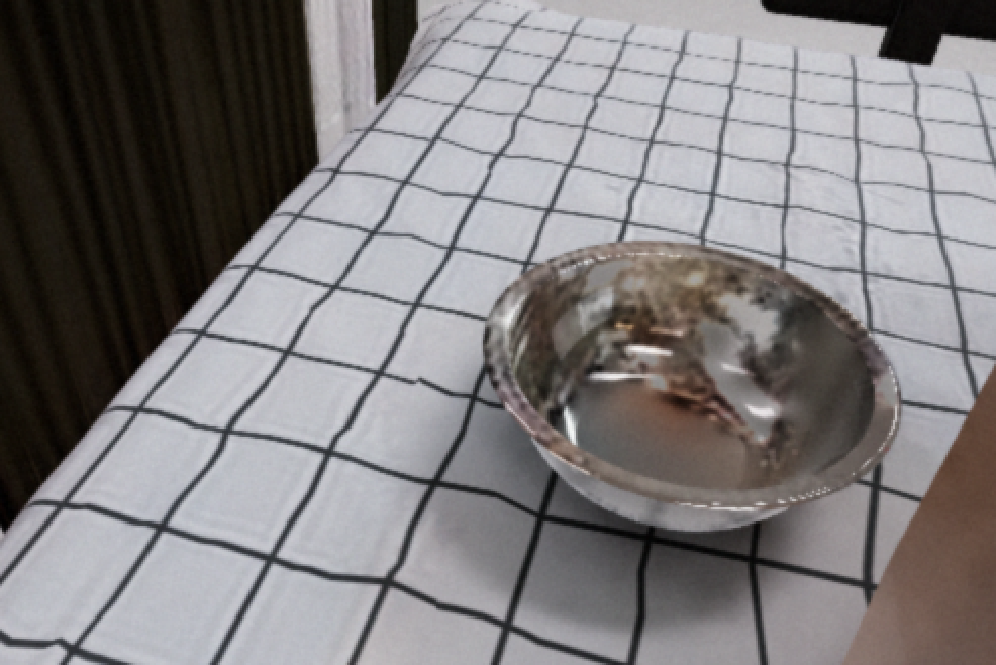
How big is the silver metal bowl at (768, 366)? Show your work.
Real size ~ 13.1 cm
Edges: (491, 386), (899, 386)
Apparent size = 899 - 491 = 408 px
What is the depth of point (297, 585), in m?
0.28
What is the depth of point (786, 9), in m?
1.16
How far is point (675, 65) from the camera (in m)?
0.59
